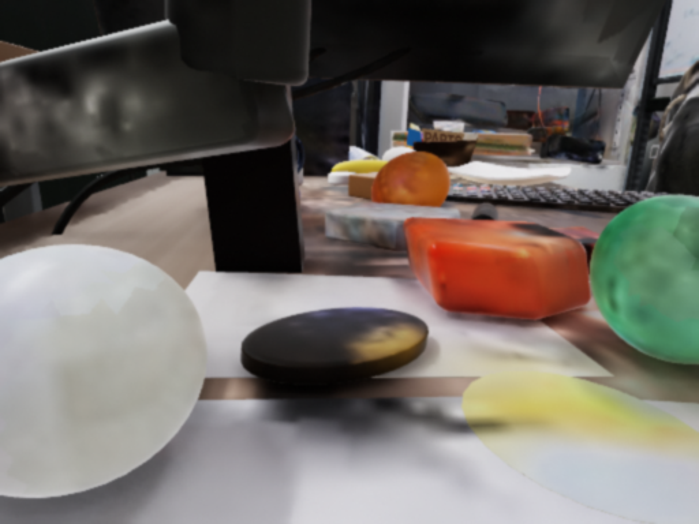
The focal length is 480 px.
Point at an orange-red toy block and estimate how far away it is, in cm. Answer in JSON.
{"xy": [507, 270], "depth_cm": 23.6}
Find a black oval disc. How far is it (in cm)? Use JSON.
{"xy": [385, 350], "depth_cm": 19.1}
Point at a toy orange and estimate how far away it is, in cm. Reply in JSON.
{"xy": [417, 184], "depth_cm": 44.4}
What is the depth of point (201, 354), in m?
0.130
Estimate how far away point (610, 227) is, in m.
0.199
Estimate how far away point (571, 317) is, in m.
0.252
